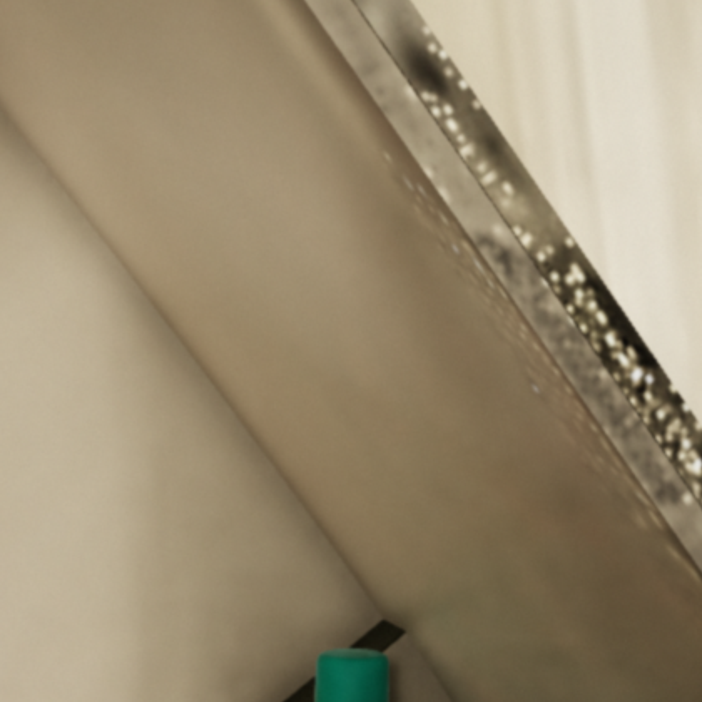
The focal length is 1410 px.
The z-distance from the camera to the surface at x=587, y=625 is 112 millimetres.
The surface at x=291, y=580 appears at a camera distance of 175 millimetres.
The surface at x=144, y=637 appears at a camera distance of 169 millimetres.
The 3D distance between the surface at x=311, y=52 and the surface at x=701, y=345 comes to 134 millimetres.
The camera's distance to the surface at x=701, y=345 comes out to 208 millimetres.
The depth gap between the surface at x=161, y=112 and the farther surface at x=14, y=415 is 47 millimetres.
